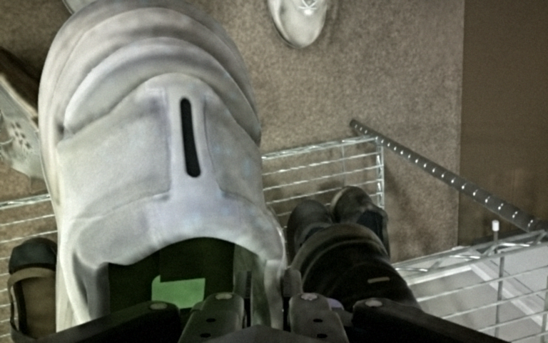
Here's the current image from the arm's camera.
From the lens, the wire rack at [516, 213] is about 56.5 cm away.
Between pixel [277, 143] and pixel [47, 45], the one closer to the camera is pixel [47, 45].
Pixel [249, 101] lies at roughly 17.9 cm from the camera.
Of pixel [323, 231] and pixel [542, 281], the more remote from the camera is pixel [542, 281].
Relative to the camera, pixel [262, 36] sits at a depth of 93.4 cm.
